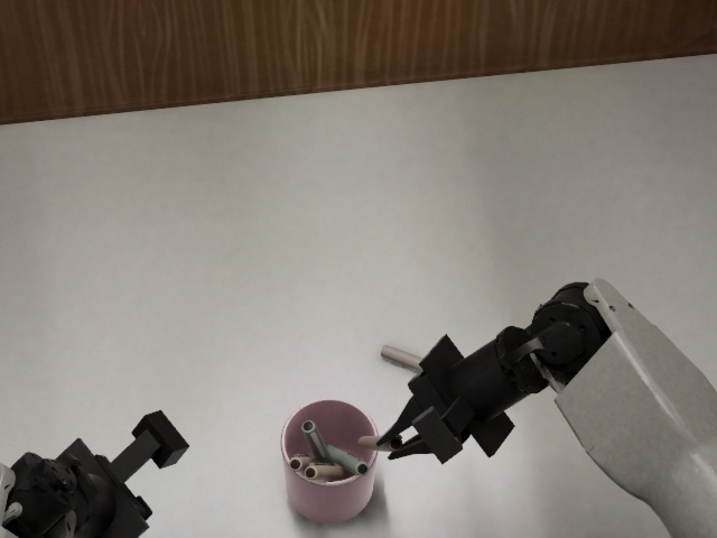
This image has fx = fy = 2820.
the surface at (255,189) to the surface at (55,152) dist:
0.7 ft.
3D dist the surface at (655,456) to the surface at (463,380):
0.7 ft.
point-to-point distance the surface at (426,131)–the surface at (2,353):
1.6 ft.
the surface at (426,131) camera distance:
9.6 ft.
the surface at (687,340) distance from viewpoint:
9.2 ft.
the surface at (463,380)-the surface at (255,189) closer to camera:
The surface at (463,380).
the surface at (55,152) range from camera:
9.5 ft.
